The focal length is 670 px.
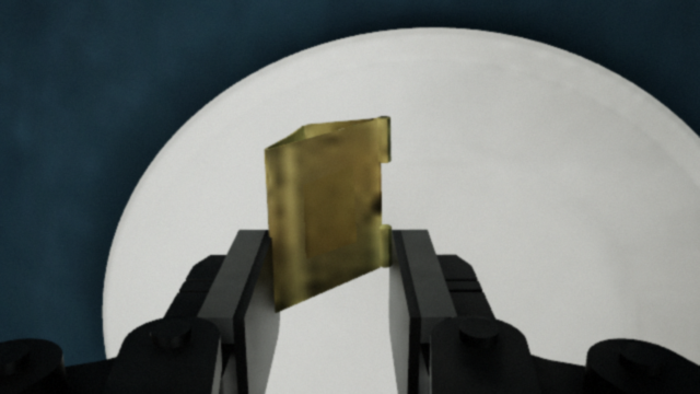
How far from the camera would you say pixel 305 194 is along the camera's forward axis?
117 millimetres

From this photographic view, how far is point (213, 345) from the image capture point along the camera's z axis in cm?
8.3

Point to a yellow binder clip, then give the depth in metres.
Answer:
(323, 216), 0.118 metres

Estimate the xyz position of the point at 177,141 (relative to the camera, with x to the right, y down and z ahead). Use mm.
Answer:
(-50, -16, 194)

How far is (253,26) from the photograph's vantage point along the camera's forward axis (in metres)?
0.196

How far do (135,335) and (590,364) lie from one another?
0.056 meters

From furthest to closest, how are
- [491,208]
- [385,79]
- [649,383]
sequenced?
[491,208]
[385,79]
[649,383]

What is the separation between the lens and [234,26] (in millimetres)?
197

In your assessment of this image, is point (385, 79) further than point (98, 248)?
No

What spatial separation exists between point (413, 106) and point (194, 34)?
0.069m

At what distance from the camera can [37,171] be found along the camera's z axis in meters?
0.219

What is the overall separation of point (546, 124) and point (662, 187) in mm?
37

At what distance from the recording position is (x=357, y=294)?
0.219 meters

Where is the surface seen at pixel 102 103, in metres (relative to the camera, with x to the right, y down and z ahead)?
(-0.078, -0.029, 0.209)

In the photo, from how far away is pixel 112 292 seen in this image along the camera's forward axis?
0.697 feet

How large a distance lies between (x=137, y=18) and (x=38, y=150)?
0.184ft

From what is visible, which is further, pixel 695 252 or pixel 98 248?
pixel 98 248

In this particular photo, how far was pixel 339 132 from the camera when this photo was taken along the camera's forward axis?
11.3 cm
